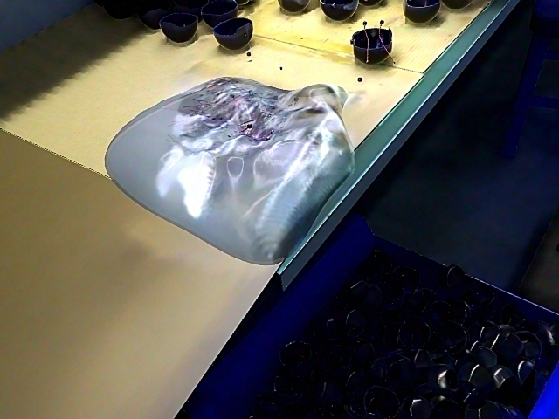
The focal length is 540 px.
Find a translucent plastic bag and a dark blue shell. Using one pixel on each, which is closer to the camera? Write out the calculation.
Translucent plastic bag: pixel (280, 170), depth ~ 59.5 cm
Dark blue shell: pixel (238, 35), depth ~ 86.1 cm
Comparison: 59.5 < 86.1
Closer: translucent plastic bag
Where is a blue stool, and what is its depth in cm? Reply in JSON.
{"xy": [543, 18], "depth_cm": 139.9}
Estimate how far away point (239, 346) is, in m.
0.706
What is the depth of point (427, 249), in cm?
147.5
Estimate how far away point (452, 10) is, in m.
0.891
